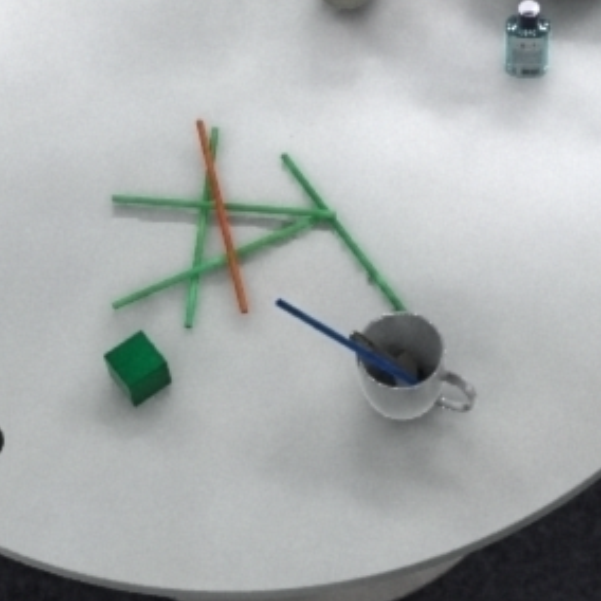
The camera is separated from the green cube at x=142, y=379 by 7.4 feet.
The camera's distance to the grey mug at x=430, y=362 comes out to 7.5 feet.
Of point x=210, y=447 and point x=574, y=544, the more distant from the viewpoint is point x=574, y=544.
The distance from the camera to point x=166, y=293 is 7.8 feet.
